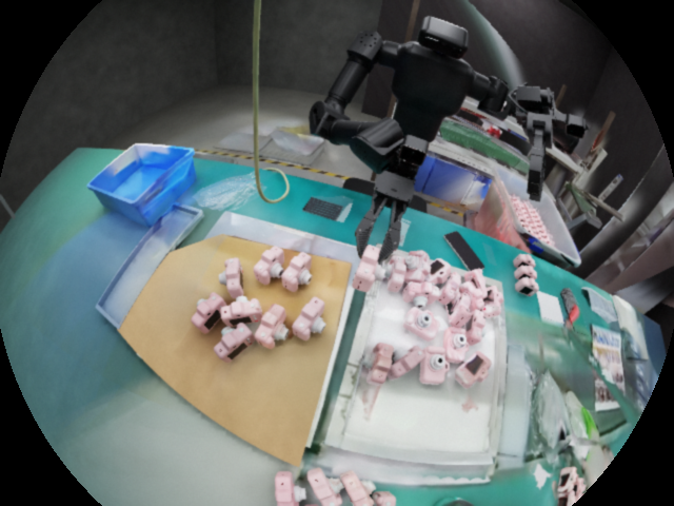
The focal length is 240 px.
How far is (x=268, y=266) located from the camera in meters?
0.492

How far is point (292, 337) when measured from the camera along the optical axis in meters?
0.457

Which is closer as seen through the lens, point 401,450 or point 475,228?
point 401,450

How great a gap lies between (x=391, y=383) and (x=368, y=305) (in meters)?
0.180

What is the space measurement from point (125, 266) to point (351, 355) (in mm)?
657

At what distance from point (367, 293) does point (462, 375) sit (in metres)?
0.289

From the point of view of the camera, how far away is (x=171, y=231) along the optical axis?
59.5 cm

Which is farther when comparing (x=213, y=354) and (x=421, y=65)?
(x=421, y=65)

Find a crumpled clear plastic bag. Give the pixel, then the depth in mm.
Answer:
(548, 394), 362 mm

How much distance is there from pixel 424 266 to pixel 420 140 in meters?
0.287

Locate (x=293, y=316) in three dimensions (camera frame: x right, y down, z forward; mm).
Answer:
(-92, 135, 485)

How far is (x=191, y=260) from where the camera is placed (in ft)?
1.734

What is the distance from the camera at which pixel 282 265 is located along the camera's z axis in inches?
22.03

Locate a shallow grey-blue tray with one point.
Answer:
(125, 295)

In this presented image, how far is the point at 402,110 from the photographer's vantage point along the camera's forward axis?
722 mm

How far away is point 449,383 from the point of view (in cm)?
43.6

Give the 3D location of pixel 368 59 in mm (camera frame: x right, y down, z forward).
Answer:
(96, -600, 564)

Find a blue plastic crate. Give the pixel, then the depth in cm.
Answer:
[136,190], 68.5 cm

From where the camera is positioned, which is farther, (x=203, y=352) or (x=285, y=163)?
(x=285, y=163)

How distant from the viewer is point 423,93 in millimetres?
626
